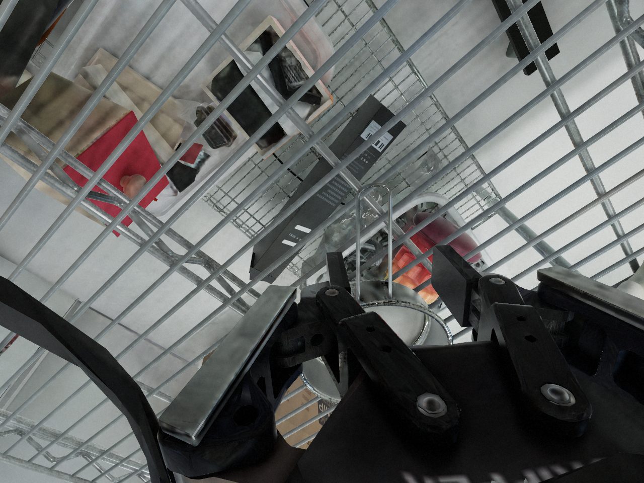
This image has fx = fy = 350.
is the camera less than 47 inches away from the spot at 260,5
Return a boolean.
true
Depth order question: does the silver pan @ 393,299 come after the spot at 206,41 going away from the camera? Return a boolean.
true
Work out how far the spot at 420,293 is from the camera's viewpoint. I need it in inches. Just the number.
27.5
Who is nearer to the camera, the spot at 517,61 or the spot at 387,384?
spot at 387,384
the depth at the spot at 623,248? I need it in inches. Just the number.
9.0
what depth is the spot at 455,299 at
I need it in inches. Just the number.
5.6
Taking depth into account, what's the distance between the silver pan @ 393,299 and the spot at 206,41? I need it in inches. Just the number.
6.2
